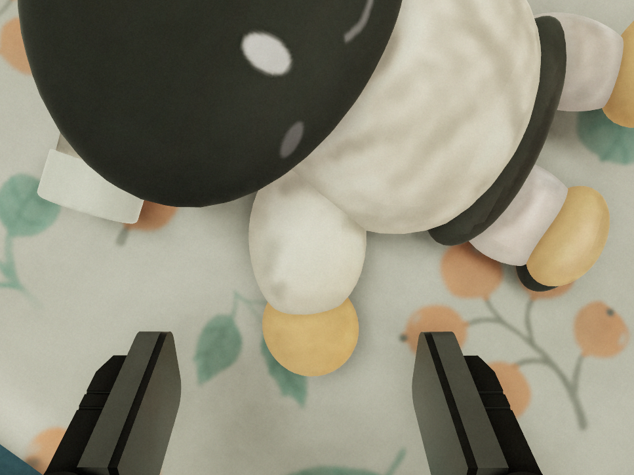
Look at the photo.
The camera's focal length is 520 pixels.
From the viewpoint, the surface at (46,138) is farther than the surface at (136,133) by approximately ten centimetres.
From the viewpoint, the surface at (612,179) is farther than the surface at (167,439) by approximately eight centimetres.
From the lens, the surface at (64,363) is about eighteen centimetres away.
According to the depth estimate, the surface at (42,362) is eighteen centimetres from the camera.
